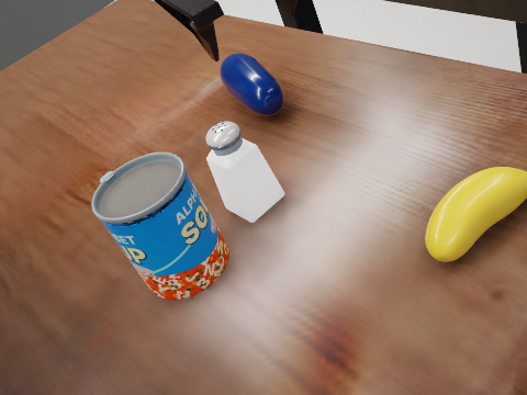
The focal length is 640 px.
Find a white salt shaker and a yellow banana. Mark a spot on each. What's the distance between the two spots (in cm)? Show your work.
White salt shaker: at (238, 181), depth ≈ 47.7 cm
Yellow banana: at (455, 226), depth ≈ 38.9 cm
Offset in the image plane ≈ 14.1 cm
Depth offset = 47.7 − 38.9 = 8.8 cm
Distance = √(offset in the image plane² + depth offset²) = √(14.1² + 8.8²) = 16.6 cm
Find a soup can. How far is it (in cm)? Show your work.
Position in the image: (143, 199)
Edge pixels: (92, 211), (184, 165)
Size in pixels = √((184 − 92)² + (211 − 165)²) = 103 px
Physical size ≈ 6.7 cm
Depth = focal length × physical size / size in pixels = 640 × 6.7 / 103 = 41.6 cm
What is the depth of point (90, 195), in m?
0.606
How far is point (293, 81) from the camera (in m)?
0.641
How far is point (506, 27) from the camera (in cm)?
200.4
